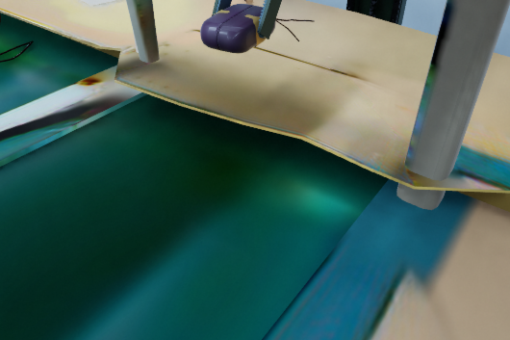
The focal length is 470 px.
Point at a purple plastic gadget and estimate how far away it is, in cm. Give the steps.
Position in the image: (239, 34)
Edge pixels: (218, 46), (258, 23)
Size in pixels = sqrt((258 - 218)^2 + (46 - 23)^2) = 46 px
Physical size ≈ 5.8 cm
Depth = focal length * physical size / size in pixels = 470 * 5.8 / 46 = 59.3 cm
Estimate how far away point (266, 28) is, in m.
0.60
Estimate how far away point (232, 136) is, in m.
0.68
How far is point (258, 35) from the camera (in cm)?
59.5
